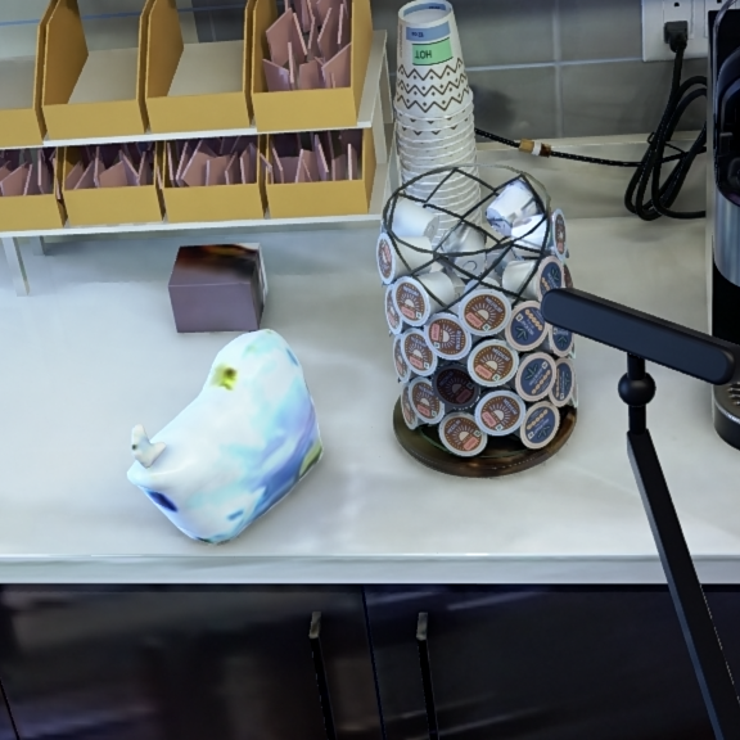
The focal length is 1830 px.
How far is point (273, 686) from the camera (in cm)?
199.7
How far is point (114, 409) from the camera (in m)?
2.10
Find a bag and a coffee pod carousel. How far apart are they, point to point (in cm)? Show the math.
Bag: pixel (207, 477), depth ≈ 183.2 cm
Coffee pod carousel: pixel (433, 398), depth ≈ 186.6 cm
Gap in the image plane ≈ 24.3 cm
Depth gap = 186.6 − 183.2 = 3.4 cm
Distance = √(gap in the image plane² + depth gap²) = √(24.3² + 3.4²) = 24.5 cm
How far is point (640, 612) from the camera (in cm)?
183.5
